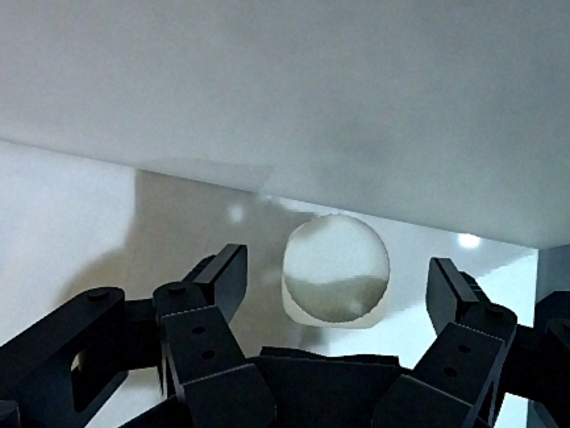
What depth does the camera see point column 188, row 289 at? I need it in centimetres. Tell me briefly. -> Roughly 11.4 centimetres.
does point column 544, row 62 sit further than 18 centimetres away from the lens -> No
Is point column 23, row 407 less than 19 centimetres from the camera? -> Yes
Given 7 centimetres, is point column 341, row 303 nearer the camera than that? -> No
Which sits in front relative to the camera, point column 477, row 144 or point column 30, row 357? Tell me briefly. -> Point column 30, row 357, I think.
